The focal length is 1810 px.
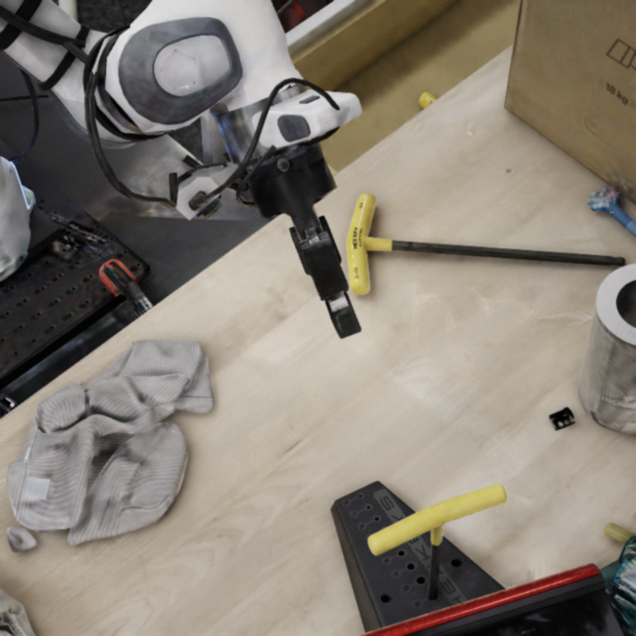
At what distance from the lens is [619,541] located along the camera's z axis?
1741 millimetres

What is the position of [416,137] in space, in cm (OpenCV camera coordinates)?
(11.2, -20.5, 204.9)

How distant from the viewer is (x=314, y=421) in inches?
71.94

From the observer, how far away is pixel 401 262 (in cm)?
194.5

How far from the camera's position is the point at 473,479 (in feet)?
5.866

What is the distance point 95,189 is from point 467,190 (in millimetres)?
457

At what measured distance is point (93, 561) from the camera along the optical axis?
173.4 centimetres

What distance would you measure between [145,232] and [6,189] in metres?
0.203

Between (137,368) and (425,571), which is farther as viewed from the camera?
(137,368)

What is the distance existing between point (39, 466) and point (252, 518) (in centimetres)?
21.3

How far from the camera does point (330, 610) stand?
170.4 centimetres

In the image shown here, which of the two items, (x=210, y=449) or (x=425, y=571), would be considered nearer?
(x=425, y=571)

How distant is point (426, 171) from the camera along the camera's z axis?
6.625 feet

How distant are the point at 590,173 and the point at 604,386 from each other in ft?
1.104

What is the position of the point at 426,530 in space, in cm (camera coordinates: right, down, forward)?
(9.3, 18.2, 154.8)

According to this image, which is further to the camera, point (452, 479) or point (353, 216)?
point (353, 216)

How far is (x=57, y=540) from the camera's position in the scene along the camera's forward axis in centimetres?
174.7
